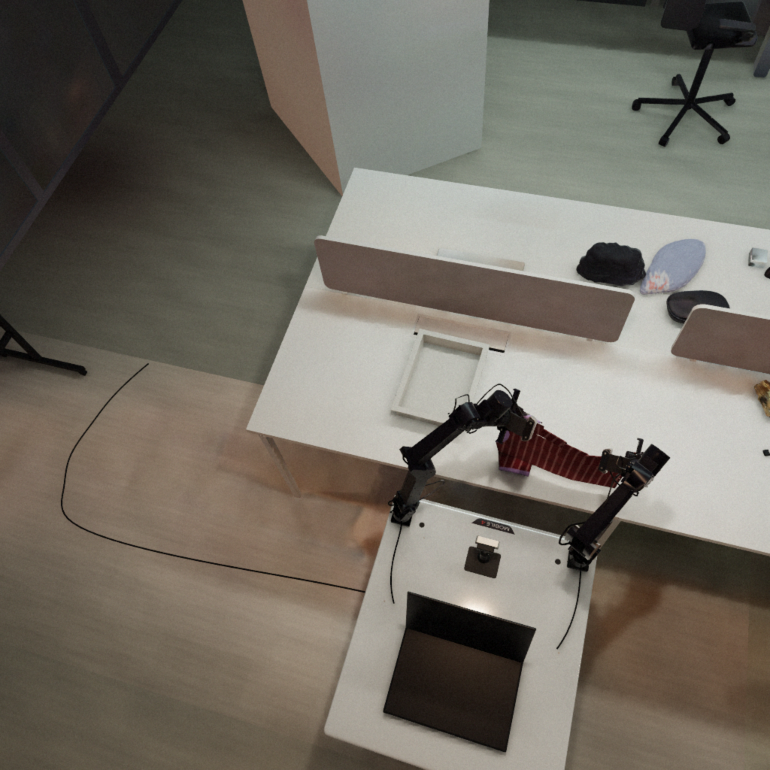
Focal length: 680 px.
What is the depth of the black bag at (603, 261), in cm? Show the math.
Physical size ≈ 25.1 cm
Edges: (580, 258), (644, 268)
Size in the image = √((644 − 580)² + (268 − 258)²) = 65 px
Distance from the camera = focal length × physical size / size in the image = 680 × 25.1 / 65 = 262.6 cm
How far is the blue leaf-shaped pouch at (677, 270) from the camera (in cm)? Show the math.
Physical size ≈ 17.2 cm
Edges: (653, 258), (692, 278)
Size in the image = √((692 − 653)² + (278 − 258)²) = 44 px
Distance from the camera = focal length × physical size / size in the image = 680 × 17.2 / 44 = 265.8 cm
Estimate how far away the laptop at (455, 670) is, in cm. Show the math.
Physical size ≈ 38.0 cm
Edges: (397, 654), (518, 689)
Size in the image = √((518 − 397)² + (689 − 654)²) = 126 px
Distance from the camera = focal length × physical size / size in the image = 680 × 38.0 / 126 = 205.1 cm
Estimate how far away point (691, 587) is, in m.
2.918
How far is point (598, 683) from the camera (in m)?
2.765
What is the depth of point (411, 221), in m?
3.052
